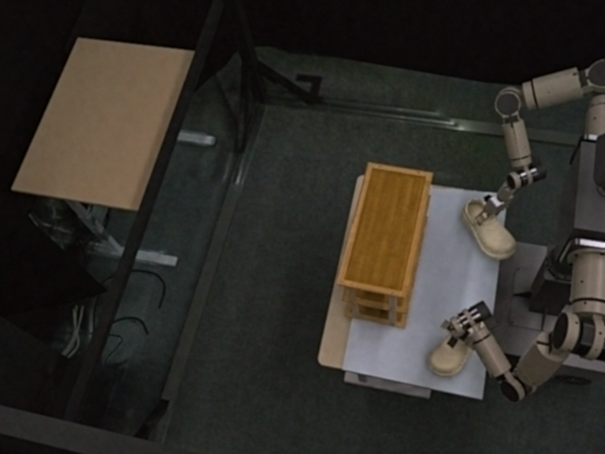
(1) Distance from camera to point (276,366): does it exceed 2 meters?
A: Yes
B: No
Solution: A
(2) what depth is the beige clog at (493,231) at
A: 1.57 meters
B: 2.61 meters
Solution: B
(3) Please estimate how far point (248,351) lies from point (298,111).
A: 1.32 meters
B: 2.65 meters
Solution: A
(4) From this vantage point, how far off is point (585,388)?
A: 9.05 meters
B: 5.25 meters
C: 3.05 meters
Solution: C
